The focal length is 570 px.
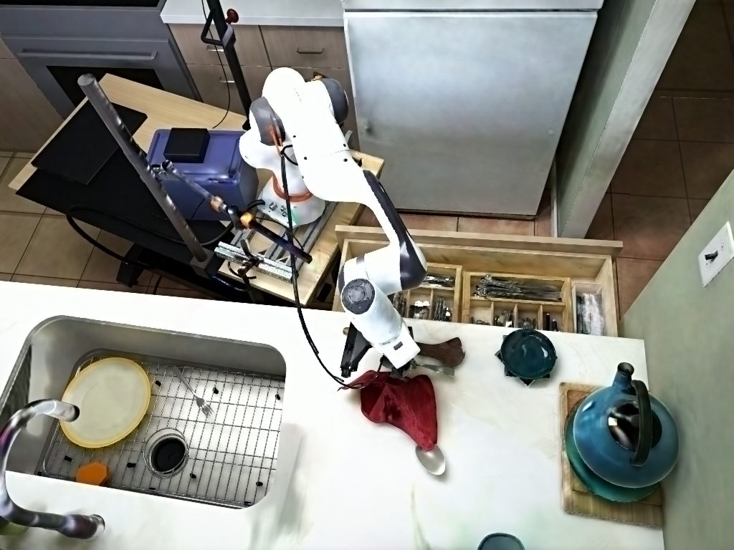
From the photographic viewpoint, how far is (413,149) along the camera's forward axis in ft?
7.557

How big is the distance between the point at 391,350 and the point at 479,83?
120.3 cm

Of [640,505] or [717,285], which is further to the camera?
[640,505]

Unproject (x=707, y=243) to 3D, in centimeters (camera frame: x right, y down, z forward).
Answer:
(64.7, -6.1, 107.7)

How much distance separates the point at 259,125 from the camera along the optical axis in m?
1.181

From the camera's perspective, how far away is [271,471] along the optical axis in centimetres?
154.0

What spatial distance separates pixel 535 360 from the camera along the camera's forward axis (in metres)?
1.358

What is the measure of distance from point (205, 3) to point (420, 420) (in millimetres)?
1767

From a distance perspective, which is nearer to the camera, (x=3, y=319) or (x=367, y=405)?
(x=367, y=405)

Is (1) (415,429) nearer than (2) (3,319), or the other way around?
(1) (415,429)

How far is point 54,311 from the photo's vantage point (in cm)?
155.5

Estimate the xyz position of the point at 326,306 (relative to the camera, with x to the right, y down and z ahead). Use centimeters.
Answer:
(-17.9, 14.1, 251.3)

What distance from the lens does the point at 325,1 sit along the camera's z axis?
6.872 feet

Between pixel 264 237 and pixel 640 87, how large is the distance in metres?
1.266

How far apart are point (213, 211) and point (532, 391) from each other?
1127mm

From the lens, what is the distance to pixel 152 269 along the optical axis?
2414mm

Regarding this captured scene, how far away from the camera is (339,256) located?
6.177 feet
